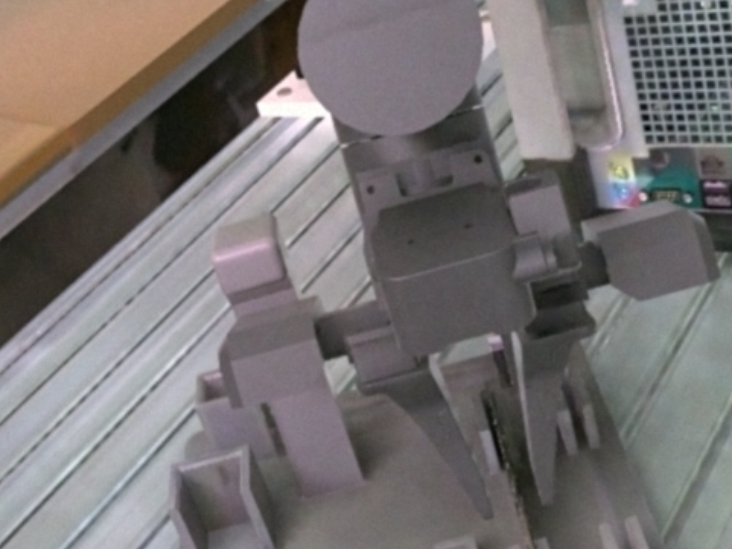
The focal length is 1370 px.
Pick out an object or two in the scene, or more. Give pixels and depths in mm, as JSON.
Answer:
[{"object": "green ram stick", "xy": [522, 514], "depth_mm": 550}]

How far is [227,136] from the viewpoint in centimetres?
192.0

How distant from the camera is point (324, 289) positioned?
0.814 m

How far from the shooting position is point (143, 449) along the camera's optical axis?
723 mm

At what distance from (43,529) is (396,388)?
26.3 centimetres

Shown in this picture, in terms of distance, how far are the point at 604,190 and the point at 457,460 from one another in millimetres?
282

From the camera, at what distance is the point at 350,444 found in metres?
0.629

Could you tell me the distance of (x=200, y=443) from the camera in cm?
70.3

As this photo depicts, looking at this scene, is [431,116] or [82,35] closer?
[431,116]

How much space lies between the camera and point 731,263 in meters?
0.748

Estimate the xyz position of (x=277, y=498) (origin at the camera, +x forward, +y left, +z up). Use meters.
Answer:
(0.648, 0.042, -0.106)

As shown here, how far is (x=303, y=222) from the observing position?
2.939 feet

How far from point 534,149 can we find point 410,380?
27.9 cm

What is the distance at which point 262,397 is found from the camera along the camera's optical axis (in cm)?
50.7

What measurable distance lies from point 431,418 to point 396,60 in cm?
16.0

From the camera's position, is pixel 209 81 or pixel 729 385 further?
pixel 209 81

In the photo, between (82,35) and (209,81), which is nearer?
(82,35)

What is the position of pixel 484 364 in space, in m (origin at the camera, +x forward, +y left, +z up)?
(0.695, -0.060, -0.045)
